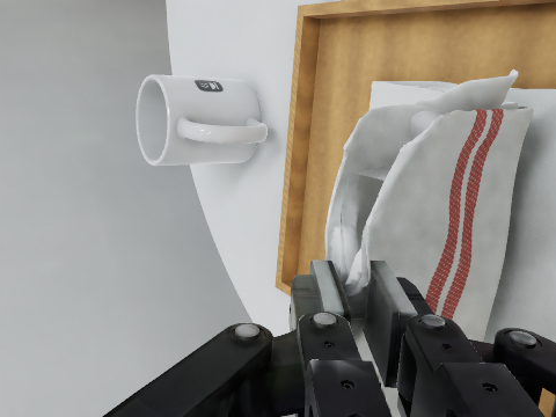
> The white mug, length end to end (cm)?
I'd put the white mug at 12.3 centimeters.
> Let me know the depth of the wooden tray seen at (305, 49). (Unit: cm)
40.6 centimeters or so.
> the white mug how wide
(Unit: cm)
It measures about 7.9 centimeters.
